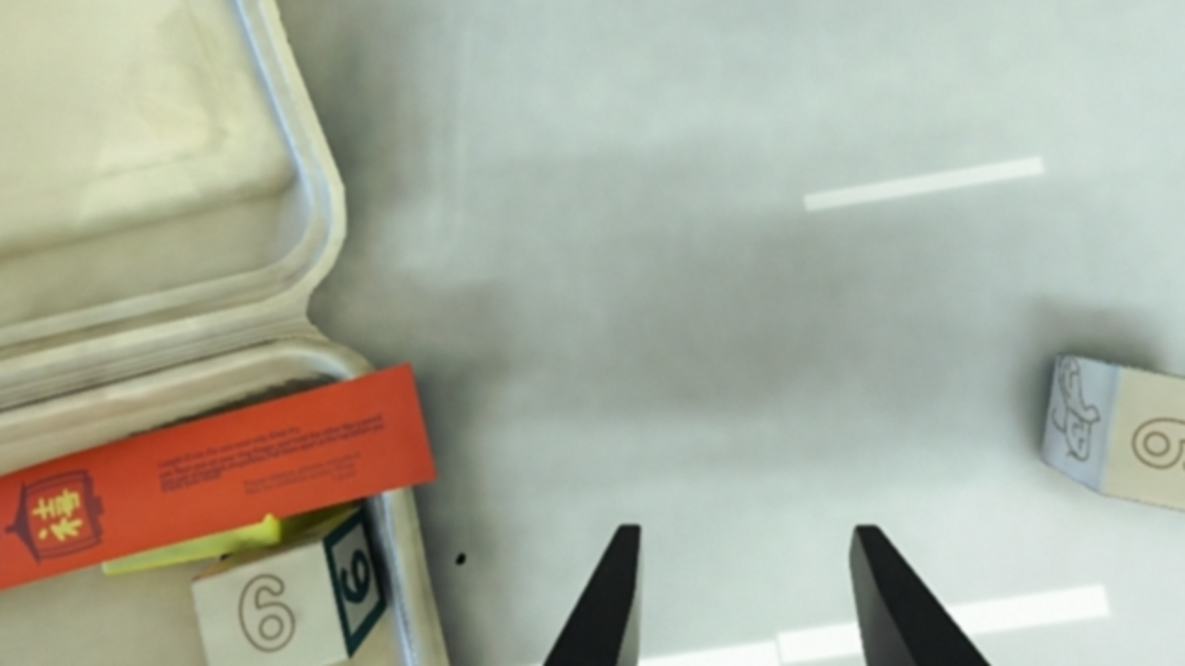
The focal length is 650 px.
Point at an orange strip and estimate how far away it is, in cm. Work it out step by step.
Pixel: (34, 509)
Endpoints: (177, 425), (205, 535)
Span in pixels = sqrt((205 - 177)^2 + (535 - 425)^2) = 114 px
Real span ≈ 2.8 cm
Depth = focal length * real span / span in pixels = 650 * 2.8 / 114 = 16.0 cm
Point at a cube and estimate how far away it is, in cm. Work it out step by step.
Pixel: (1102, 416)
Endpoints: (1131, 500), (1157, 371)
Span in pixels = sqrt((1157 - 1131)^2 + (500 - 371)^2) = 132 px
Real span ≈ 3.0 cm
Depth = focal length * real span / span in pixels = 650 * 3.0 / 132 = 14.8 cm
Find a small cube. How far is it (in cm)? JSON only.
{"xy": [275, 618], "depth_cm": 15.6}
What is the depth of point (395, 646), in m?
0.186
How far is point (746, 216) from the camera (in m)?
0.189
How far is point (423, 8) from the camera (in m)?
0.199
